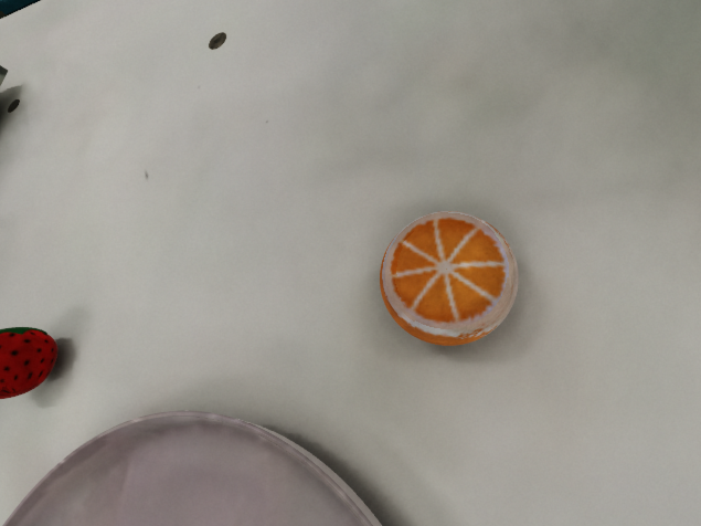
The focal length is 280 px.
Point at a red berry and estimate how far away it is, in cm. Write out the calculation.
Position in the image: (29, 348)
Opposite edges: (7, 328), (7, 397)
Apparent span = 397 − 328 = 69 px
Physical span ≈ 4.3 cm
Depth = focal length × physical span / apparent span = 280 × 4.3 / 69 = 17.4 cm
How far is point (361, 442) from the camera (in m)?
0.133
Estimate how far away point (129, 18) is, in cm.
31.9
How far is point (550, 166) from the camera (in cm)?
14.3
